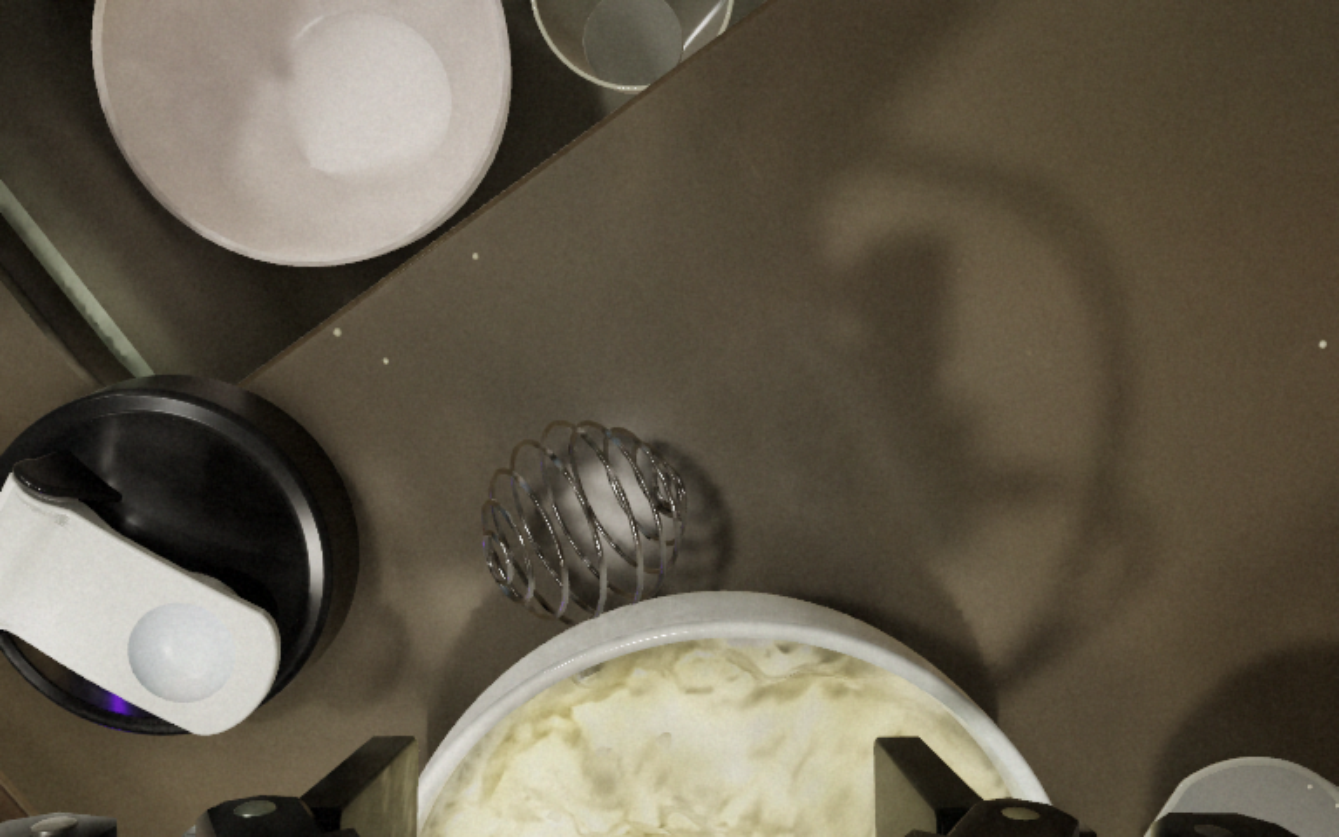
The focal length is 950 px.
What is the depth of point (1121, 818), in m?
0.289
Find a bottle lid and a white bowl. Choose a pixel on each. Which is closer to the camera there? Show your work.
Bottle lid: pixel (218, 497), depth ~ 23.9 cm
White bowl: pixel (520, 679), depth ~ 20.9 cm
Compare the depths: 20.9 < 23.9
Answer: white bowl
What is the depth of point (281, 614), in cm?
24.8
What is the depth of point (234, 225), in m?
0.381
